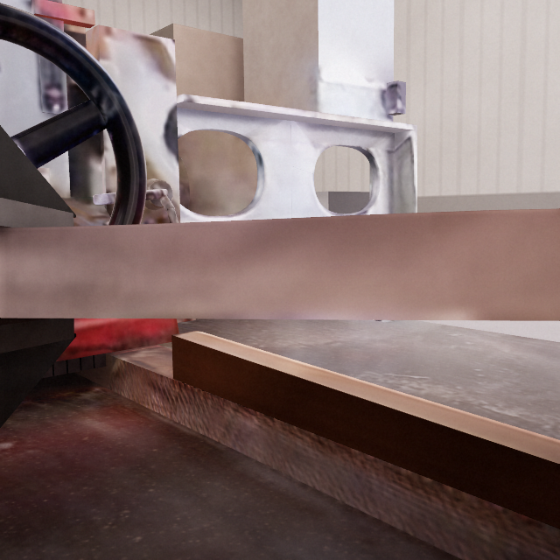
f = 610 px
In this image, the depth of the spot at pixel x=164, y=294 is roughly 11.9 centimetres.
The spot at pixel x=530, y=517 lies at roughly 24.8 centimetres from the camera.
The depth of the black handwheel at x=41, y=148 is 45.7 centimetres.
